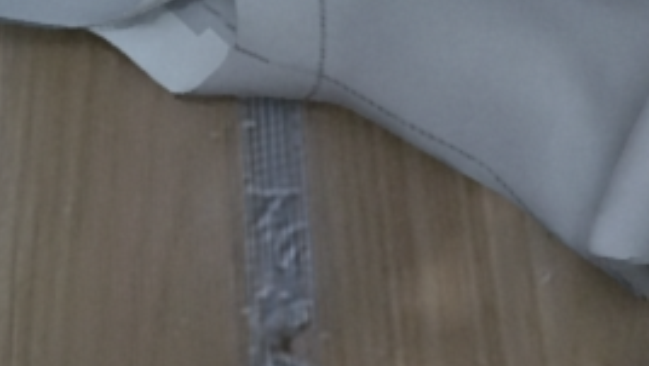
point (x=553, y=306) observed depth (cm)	44.2
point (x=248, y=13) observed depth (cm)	48.1
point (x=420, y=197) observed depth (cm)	47.2
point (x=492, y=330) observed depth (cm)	44.5
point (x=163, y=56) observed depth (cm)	52.6
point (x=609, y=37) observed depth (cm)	45.5
